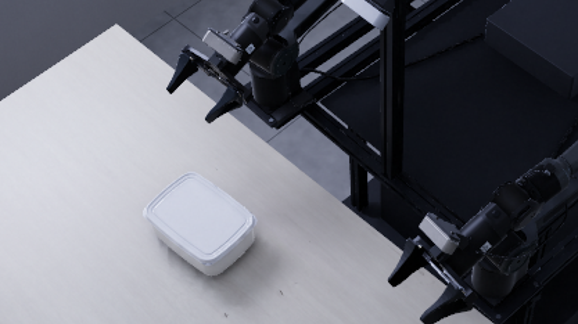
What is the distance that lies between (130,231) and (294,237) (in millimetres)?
309

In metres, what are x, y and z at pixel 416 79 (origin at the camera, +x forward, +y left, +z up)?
(2.148, -0.264, 0.171)

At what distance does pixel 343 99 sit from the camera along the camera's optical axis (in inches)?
83.88

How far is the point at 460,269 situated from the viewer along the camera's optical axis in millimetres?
1620

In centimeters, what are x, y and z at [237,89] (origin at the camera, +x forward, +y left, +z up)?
(189.6, 9.4, 13.3)

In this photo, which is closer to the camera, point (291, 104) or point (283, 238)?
point (283, 238)

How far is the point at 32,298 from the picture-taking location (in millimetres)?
1883

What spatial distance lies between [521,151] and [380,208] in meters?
0.56

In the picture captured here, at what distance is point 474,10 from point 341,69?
1.125 ft

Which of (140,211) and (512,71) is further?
(512,71)

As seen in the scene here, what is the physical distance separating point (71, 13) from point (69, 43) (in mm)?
110

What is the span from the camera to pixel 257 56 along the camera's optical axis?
6.501 feet

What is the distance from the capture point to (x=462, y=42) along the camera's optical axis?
2.19 m

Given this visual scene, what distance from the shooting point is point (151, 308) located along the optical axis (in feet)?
6.08

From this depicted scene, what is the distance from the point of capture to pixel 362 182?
8.129 feet

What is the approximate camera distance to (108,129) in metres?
2.11

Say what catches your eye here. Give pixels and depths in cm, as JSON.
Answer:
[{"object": "white container", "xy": [241, 245], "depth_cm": 188.2}]

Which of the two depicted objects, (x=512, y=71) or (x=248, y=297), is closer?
(x=248, y=297)
